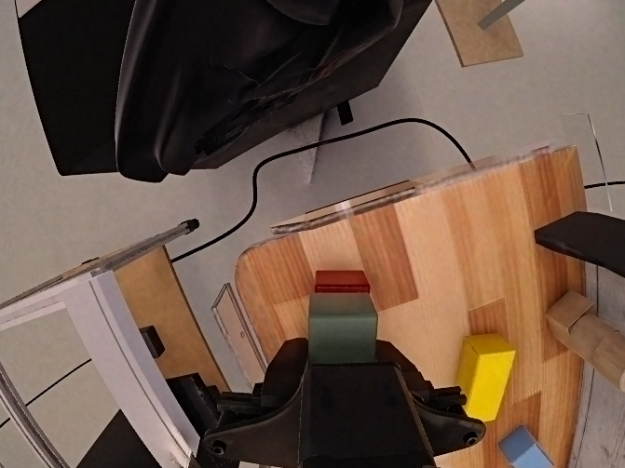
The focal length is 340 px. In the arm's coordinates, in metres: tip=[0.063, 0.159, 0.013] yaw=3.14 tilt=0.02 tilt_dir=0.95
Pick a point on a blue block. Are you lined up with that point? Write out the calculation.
Blue block: pixel (526, 453)
Spot straight below the gripper: (335, 326)
Gap right in the picture ≈ 0.164 m
Gap up in the picture ≈ -0.125 m
Picture right, in the arm's axes = (cos(yaw), sin(yaw)) = (cos(3.14), sin(3.14)) = (-1.000, 0.002)
Picture up, in the arm's axes = (-sin(yaw), cos(yaw)) = (-0.002, -1.000)
Move = gap right × picture right + gap up × picture up = 0.164 × (-1.000, 0.002) + (-0.125) × (-0.002, -1.000) = (-0.164, 0.125) m
Goal = tip + move = (0.063, 0.159) + (-0.164, 0.125) = (-0.101, 0.284) m
Length of the move = √((-0.164)² + 0.125²) = 0.206 m
Lined up (within 0.02 m)? 0.206 ≥ 0.02, so no
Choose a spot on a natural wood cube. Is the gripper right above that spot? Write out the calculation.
Natural wood cube: pixel (574, 307)
Spot straight below the gripper: (335, 326)
Gap right in the picture ≈ 0.173 m
Gap up in the picture ≈ 0.005 m
Picture right, in the arm's axes = (cos(yaw), sin(yaw)) = (cos(3.14), sin(3.14)) = (-1.000, 0.002)
Picture up, in the arm's axes = (-sin(yaw), cos(yaw)) = (-0.002, -1.000)
Move = gap right × picture right + gap up × picture up = 0.173 × (-1.000, 0.002) + 0.005 × (-0.002, -1.000) = (-0.173, -0.005) m
Goal = tip + move = (0.063, 0.159) + (-0.173, -0.005) = (-0.110, 0.154) m
Length of the move = √((-0.173)² + (-0.005)²) = 0.173 m
Lined up (within 0.02 m)? 0.173 ≥ 0.02, so no
